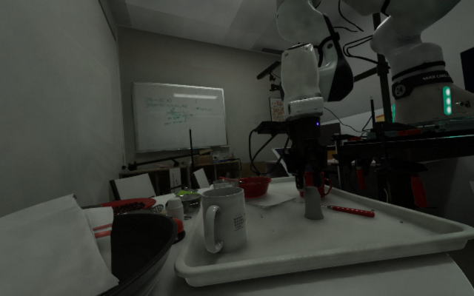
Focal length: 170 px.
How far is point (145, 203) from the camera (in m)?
0.627
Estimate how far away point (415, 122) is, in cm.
48.2
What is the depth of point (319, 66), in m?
0.492
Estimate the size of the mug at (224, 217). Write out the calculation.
Real size ≈ 12.3 cm
Edge pixels: (222, 187), (227, 253)
Size in pixels = √((227 - 222)² + (253 - 187)²) = 66 px
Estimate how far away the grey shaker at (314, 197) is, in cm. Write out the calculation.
Real size ≈ 7.5 cm
Edge pixels: (314, 186), (314, 219)
Size in pixels = 219 - 186 = 33 px
Depth = focal length × real size / size in pixels = 170 × 7.5 / 33 = 38.6 cm
